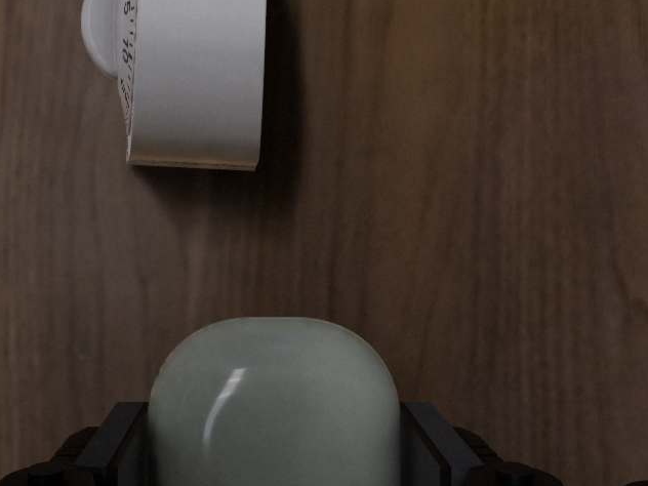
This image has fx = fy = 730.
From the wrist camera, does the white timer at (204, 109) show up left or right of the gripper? left
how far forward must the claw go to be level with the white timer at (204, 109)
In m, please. 0.048 metres
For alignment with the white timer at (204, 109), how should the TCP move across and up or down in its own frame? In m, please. 0.016 metres left; 0.072 metres up
